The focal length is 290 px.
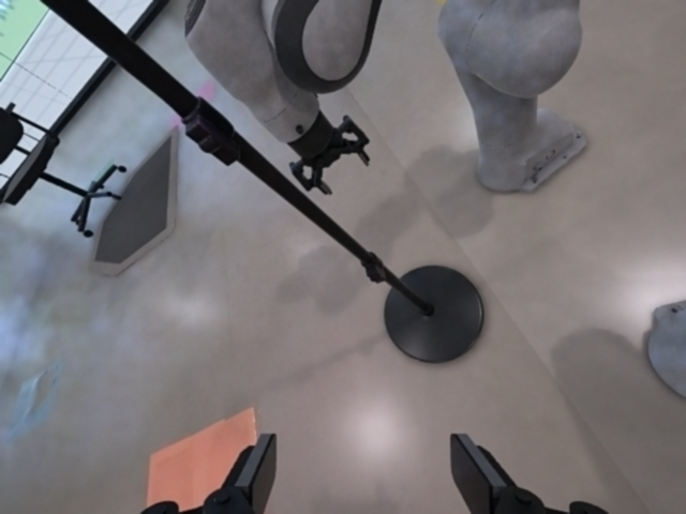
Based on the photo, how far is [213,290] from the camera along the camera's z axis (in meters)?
1.152

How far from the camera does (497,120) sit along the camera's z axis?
0.534m

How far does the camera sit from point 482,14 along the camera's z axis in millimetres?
417

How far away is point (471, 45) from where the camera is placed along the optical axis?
440 mm

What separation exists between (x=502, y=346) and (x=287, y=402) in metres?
0.565

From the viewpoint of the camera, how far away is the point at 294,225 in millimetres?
1049

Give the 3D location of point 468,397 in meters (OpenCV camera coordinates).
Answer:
(0.256, 0.287, 0.580)

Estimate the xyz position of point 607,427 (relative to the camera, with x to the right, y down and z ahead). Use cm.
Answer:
(43.4, 28.1, 46.8)

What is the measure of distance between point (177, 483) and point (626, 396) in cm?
116.1

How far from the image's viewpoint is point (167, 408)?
1.032 metres

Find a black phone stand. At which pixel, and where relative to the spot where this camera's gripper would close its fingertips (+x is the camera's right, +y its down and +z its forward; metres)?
(424, 297), offset (0.185, 0.000, 0.535)

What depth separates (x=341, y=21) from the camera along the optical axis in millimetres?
262

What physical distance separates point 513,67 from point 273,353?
34.01 inches

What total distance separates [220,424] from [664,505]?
97.7 cm

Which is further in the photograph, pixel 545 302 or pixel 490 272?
pixel 490 272

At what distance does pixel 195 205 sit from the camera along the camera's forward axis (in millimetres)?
1511

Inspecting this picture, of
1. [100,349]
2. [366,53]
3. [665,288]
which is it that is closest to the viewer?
[366,53]

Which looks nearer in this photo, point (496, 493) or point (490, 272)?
point (496, 493)
